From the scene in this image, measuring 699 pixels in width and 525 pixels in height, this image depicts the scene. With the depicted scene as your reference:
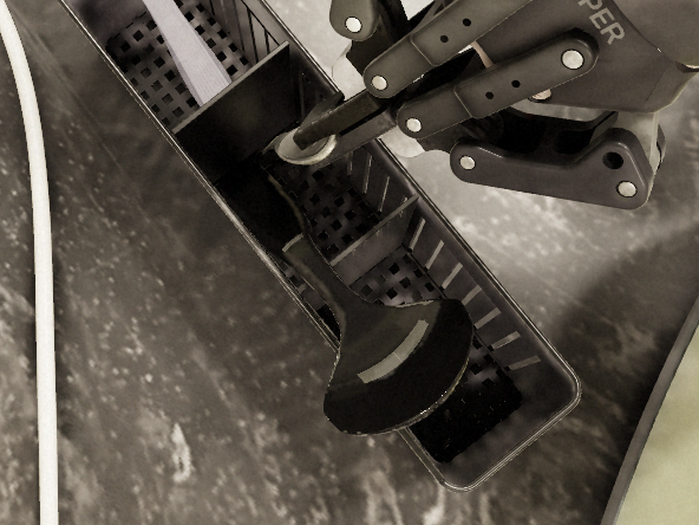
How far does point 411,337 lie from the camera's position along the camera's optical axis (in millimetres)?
417

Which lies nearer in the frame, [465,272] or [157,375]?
[465,272]

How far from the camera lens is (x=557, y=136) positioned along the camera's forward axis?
0.375 meters

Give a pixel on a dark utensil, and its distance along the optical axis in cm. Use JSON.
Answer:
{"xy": [282, 143], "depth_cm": 42.9}

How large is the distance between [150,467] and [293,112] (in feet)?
0.554

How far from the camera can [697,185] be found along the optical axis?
0.552 metres

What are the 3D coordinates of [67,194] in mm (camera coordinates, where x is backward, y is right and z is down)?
(-552, -129, -31)

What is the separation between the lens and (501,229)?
550 mm

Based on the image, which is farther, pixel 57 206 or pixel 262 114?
pixel 57 206

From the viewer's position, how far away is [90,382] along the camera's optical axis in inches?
21.31

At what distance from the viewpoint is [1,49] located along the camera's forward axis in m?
0.561

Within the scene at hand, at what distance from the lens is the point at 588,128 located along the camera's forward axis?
1.225ft

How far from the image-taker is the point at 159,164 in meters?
0.554

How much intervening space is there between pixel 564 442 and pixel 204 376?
15.9 cm

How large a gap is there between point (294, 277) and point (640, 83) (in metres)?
0.241

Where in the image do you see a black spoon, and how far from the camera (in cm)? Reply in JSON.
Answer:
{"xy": [419, 342], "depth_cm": 41.4}

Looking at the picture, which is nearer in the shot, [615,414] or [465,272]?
[465,272]

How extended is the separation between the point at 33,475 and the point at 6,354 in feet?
0.183

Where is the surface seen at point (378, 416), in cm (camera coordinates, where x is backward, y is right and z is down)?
(-38.9, 0.9, 4.9)
